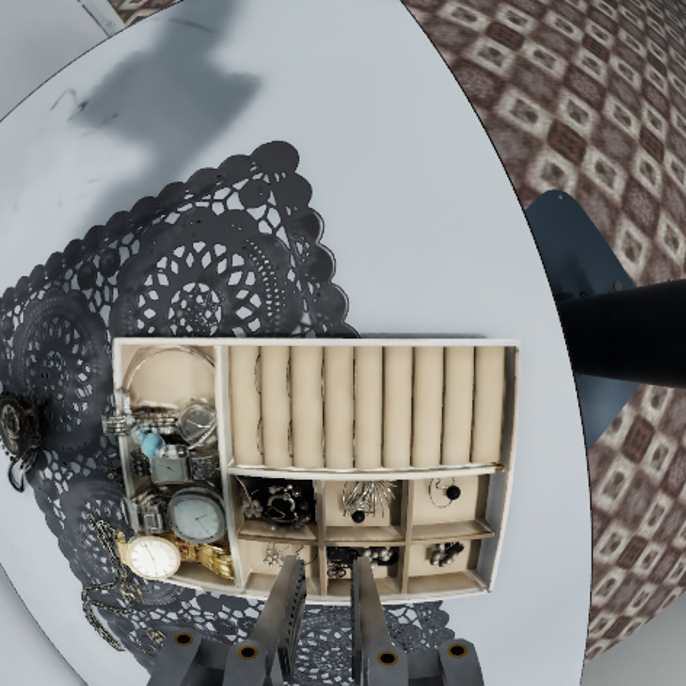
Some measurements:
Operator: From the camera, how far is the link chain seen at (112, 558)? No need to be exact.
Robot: 8 in
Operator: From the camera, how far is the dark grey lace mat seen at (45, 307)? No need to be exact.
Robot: 8 in
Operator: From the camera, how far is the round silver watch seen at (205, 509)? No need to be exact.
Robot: 7 in
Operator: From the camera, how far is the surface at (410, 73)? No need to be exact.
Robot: 7 in
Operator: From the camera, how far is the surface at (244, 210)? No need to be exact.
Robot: 7 in
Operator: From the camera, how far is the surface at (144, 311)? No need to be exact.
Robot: 8 in
